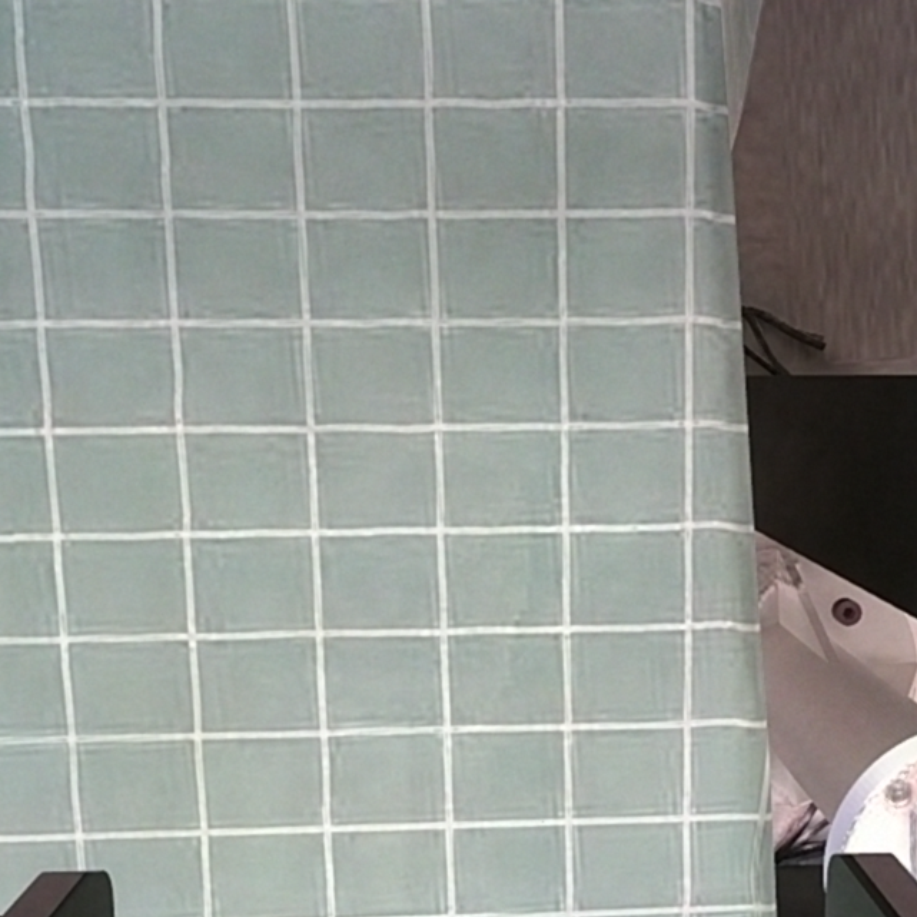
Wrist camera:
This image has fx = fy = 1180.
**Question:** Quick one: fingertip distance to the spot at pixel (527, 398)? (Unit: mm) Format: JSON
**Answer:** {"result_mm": 303}

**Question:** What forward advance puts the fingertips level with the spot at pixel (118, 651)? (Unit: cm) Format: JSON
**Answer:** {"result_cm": 29.6}

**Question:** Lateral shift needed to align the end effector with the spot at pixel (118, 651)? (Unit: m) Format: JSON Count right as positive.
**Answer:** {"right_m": -0.135}

